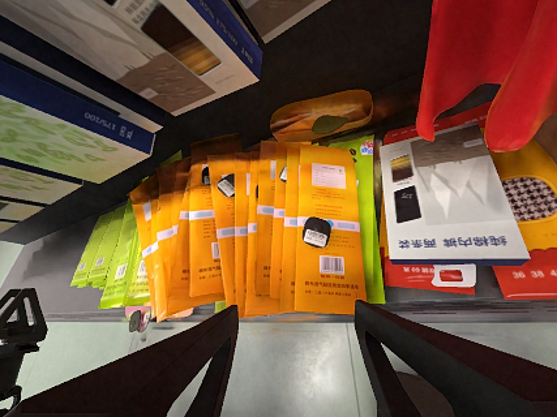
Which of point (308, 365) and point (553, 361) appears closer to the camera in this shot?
point (553, 361)

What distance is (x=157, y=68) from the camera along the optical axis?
0.203 m

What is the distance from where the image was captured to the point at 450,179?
0.946 feet

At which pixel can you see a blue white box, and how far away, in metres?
[466,216], 0.259 metres

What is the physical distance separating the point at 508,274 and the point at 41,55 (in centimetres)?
53.9

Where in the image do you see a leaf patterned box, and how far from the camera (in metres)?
(51, 115), 0.209 metres

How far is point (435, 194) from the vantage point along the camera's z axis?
11.46 inches

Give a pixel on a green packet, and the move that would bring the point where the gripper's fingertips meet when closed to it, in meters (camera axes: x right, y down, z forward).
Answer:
(364, 166), offset (0.148, -0.129, 0.283)

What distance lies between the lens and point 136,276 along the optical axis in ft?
1.442

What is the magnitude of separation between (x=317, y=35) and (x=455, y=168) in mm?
330

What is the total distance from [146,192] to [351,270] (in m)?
0.461

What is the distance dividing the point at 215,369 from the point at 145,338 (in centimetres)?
91.8

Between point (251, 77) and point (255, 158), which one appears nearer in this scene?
point (251, 77)

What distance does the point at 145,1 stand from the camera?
14.9 cm

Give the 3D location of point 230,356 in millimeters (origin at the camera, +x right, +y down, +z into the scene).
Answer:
(-20, 63, 94)

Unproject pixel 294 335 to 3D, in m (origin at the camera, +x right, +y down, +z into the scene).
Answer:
(0.040, 0.303, 0.522)

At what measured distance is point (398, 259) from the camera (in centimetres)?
28.7

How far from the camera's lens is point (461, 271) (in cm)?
26.7

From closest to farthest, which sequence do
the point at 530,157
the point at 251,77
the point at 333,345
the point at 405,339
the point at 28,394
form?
the point at 405,339 → the point at 251,77 → the point at 530,157 → the point at 333,345 → the point at 28,394

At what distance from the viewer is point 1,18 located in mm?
196
